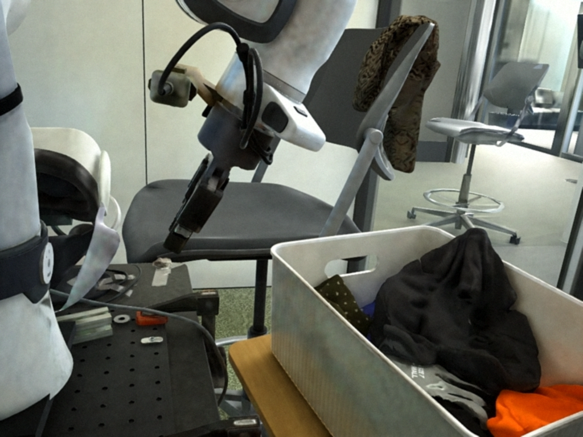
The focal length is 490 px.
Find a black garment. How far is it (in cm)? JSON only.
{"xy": [462, 333], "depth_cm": 62.6}
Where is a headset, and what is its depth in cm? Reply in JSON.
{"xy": [60, 162], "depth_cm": 57.4}
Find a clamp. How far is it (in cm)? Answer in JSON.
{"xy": [209, 299], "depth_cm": 60.9}
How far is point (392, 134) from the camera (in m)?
1.049
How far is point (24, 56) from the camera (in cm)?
187.4
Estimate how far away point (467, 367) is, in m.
0.605
